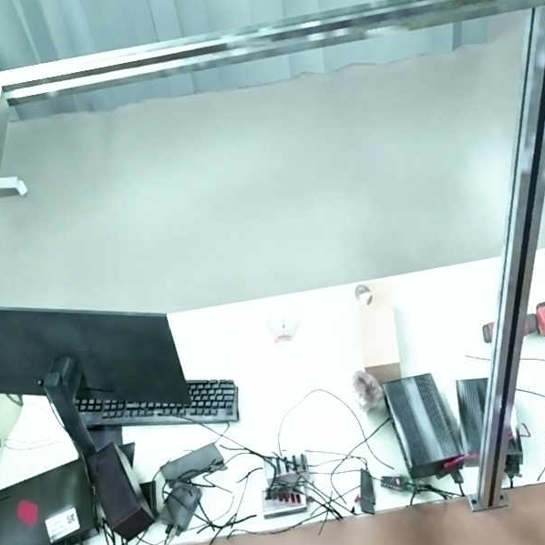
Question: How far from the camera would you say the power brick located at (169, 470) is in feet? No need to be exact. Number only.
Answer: 6

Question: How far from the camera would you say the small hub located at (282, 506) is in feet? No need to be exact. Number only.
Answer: 6

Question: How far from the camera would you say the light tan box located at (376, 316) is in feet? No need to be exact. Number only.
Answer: 7

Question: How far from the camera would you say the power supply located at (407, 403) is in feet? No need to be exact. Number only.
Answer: 6

